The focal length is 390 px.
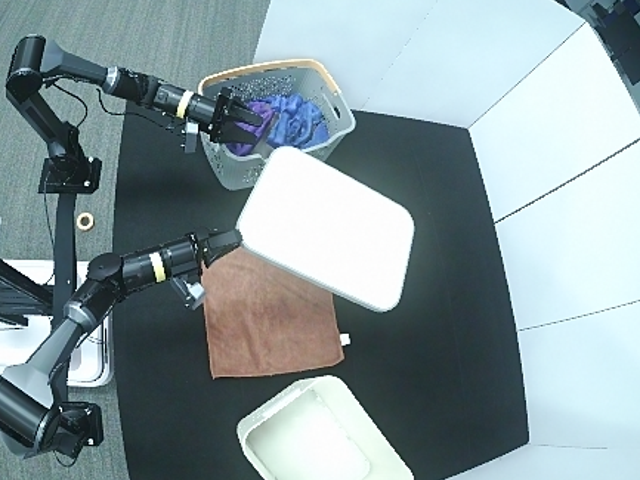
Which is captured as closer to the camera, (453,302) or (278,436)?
(278,436)

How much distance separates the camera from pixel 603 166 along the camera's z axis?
872mm

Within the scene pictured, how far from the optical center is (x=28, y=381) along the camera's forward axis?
14.55 inches

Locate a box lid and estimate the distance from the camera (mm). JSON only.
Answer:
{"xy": [284, 213], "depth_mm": 717}

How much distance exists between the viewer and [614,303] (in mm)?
841

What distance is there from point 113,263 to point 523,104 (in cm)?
127.8

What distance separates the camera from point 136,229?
2.971 ft

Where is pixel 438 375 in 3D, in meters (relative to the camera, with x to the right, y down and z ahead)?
(0.337, 0.392, 1.040)

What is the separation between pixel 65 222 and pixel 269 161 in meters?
0.556

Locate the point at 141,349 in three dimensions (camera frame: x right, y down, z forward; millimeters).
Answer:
(-417, 255, 821)

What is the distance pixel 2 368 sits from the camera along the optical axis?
1062mm

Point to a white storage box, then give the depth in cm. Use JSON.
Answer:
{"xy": [303, 437], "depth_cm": 86.9}

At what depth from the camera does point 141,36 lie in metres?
1.948

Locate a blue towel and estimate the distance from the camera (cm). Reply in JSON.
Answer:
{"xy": [293, 132], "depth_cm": 103.1}

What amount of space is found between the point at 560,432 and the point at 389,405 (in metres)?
0.592

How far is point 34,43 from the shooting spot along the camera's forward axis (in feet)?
1.551

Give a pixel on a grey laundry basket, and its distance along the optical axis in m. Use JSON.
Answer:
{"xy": [308, 74], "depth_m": 1.051}

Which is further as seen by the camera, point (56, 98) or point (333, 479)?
point (56, 98)

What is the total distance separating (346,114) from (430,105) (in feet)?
1.455

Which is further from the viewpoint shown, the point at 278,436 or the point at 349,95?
the point at 349,95

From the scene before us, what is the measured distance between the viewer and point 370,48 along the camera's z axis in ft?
3.241
